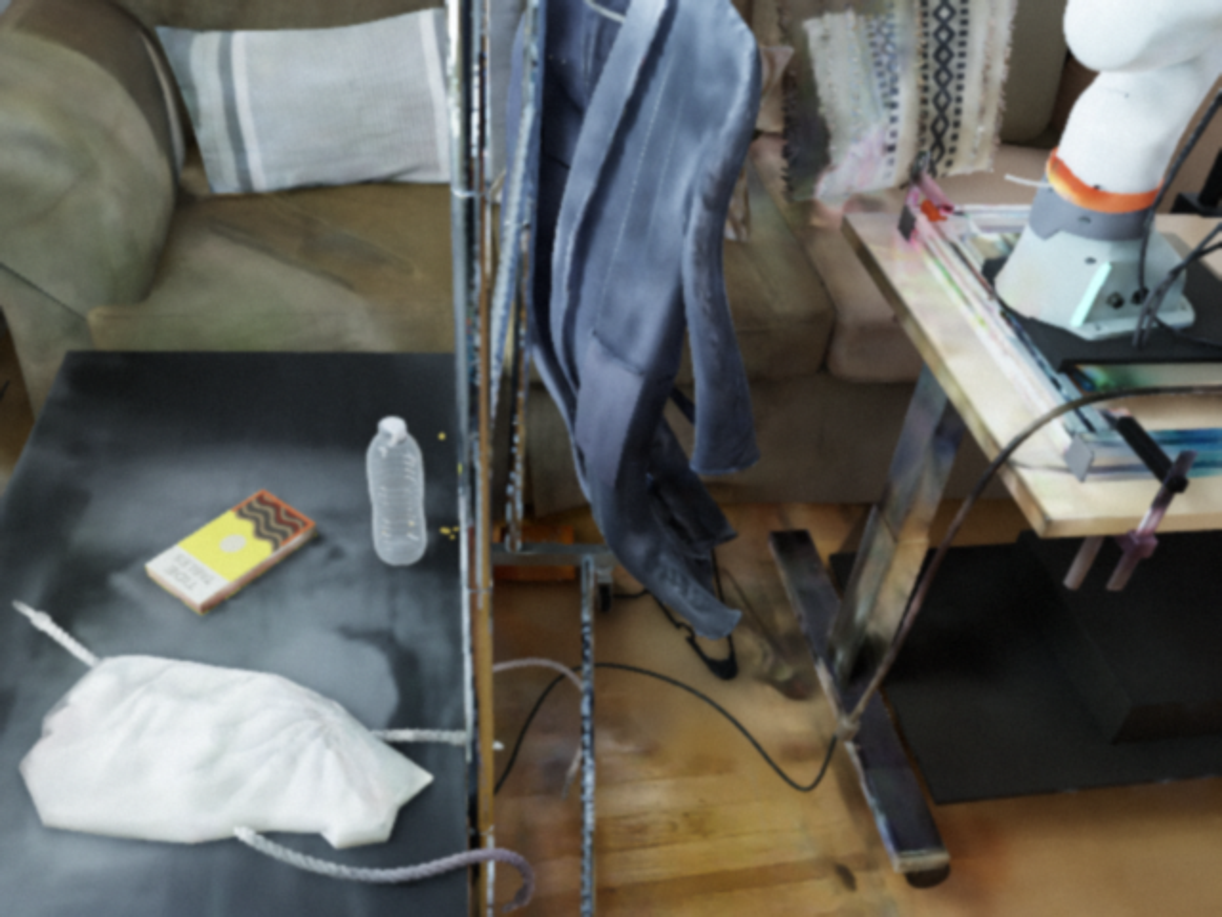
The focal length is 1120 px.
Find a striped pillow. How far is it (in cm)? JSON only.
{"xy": [317, 79], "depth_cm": 199.6}
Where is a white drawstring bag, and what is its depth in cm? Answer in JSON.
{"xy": [125, 732], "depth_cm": 107.6}
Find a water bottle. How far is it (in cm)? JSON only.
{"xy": [398, 509], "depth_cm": 127.5}
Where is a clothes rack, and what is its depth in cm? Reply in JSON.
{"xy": [472, 239], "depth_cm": 71.3}
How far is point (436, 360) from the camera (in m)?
1.667
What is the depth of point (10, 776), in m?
1.080
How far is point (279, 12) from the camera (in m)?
2.066
